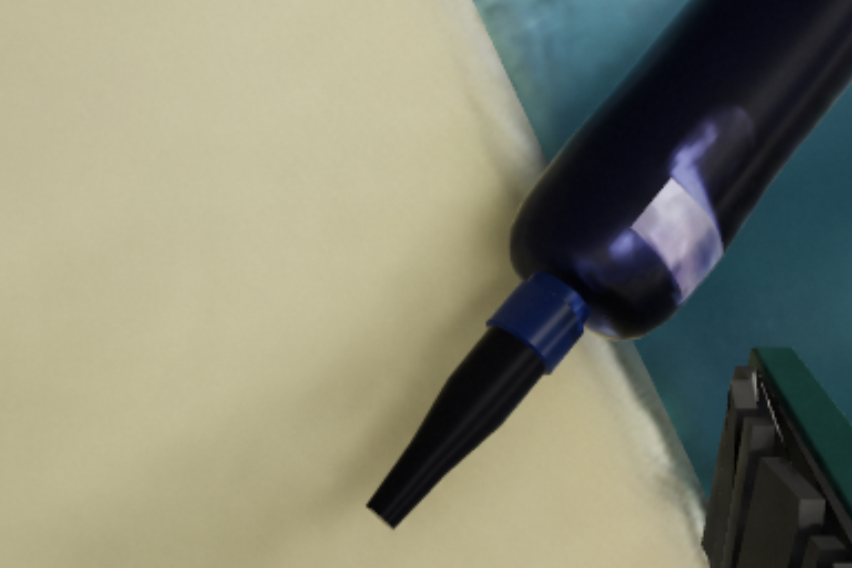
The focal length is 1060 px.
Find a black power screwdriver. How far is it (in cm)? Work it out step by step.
Location: (688, 129)
Opposite edges: (652, 42), (796, 150)
Size in pixels = sqrt((796 - 652)^2 + (150 - 42)^2) = 180 px
Real size: about 3.6 cm
Distance from the camera = focal length * real size / size in pixels = 1060 * 3.6 / 180 = 21.2 cm
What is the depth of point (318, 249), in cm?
21.3
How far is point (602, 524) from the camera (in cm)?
23.2
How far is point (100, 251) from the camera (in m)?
0.200
